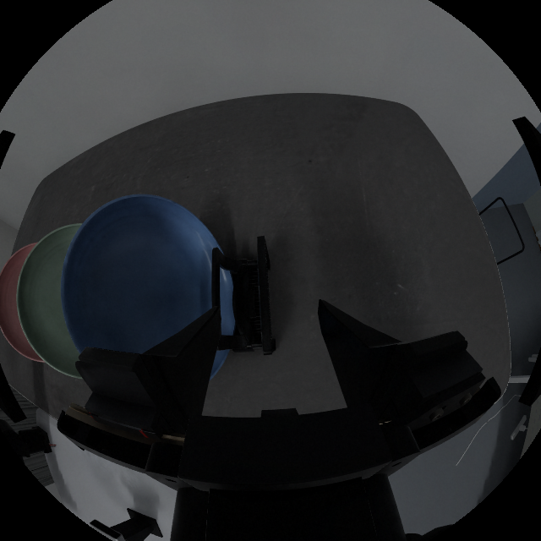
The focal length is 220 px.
| depth of the black dish rack at column 250, row 309 (centimeters) | 25.9 |
| depth of the point at column 97, row 296 (centimeters) | 14.0 |
| the point at column 133, row 275 depth (centimeters) | 17.6 |
